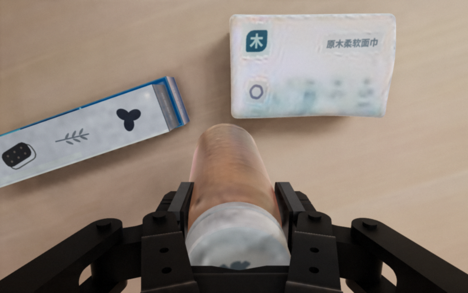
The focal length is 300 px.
Please estimate the real-world length of the white tissue pack seen at (300, 54), taking its longest visible dimension. (in centimetres) A rough figure will do. Say it as you would aloud. Answer: fourteen centimetres
Does the white tissue pack seen at (300, 54) surpass 6 centimetres in width? (yes/no) Answer: yes
please estimate depth for the white cookie box seen at (65, 136)
(in centimetres) A rough figure will do. Say it as you would aloud. Answer: twenty-seven centimetres
Could you estimate how far the white tissue pack seen at (300, 54) is from the camera? (in centimetres) A rough figure will do. Say it as you would aloud. Answer: twenty-seven centimetres
